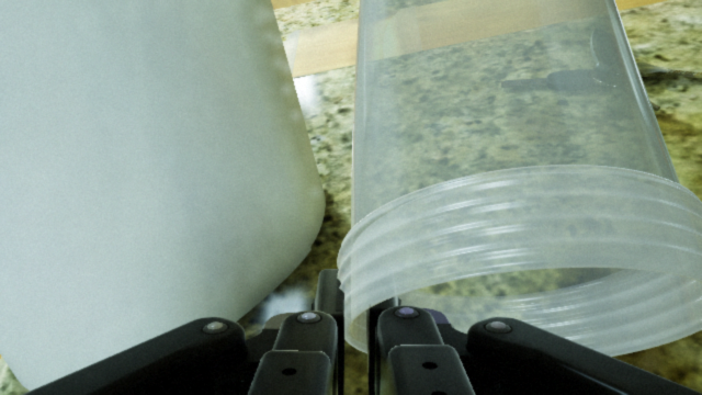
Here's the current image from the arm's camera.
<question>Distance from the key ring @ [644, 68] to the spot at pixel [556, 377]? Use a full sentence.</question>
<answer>Taking depth into account, the spot at pixel [556, 377] and the key ring @ [644, 68] are 29.8 centimetres apart.</answer>
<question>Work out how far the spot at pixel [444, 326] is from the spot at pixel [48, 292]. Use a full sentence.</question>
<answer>The spot at pixel [48, 292] lies at a distance from the spot at pixel [444, 326] of about 16.2 centimetres.</answer>
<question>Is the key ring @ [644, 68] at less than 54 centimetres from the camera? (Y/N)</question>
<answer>Y</answer>
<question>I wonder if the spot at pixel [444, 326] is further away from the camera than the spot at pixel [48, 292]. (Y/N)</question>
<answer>N</answer>
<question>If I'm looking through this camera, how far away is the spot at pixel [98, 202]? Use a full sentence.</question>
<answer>The spot at pixel [98, 202] appears at a camera distance of 20.7 centimetres.</answer>
